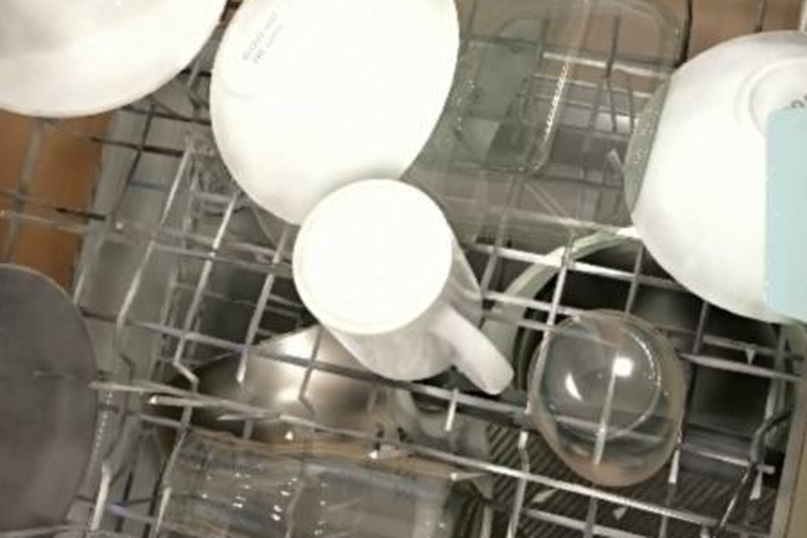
<question>What is the true 3D distance from the glass dish at [540, 171] to the white mug at [373, 287]? Reply in plain English.</question>
<answer>Straight-line distance, the glass dish at [540, 171] to the white mug at [373, 287]: 0.099 meters.</answer>
<question>Find the true width of the clear glass container at [612, 395]. Reply in plain English.</question>
<answer>A grasp on the clear glass container at [612, 395] requires a jaw opening of about 0.070 meters.</answer>
<question>between the dishwasher rack at [438, 436] and the white mug at [373, 287] which is further from camera
Reply in plain English.</question>
<answer>Between the dishwasher rack at [438, 436] and the white mug at [373, 287], the one lying at greater depth is the dishwasher rack.</answer>
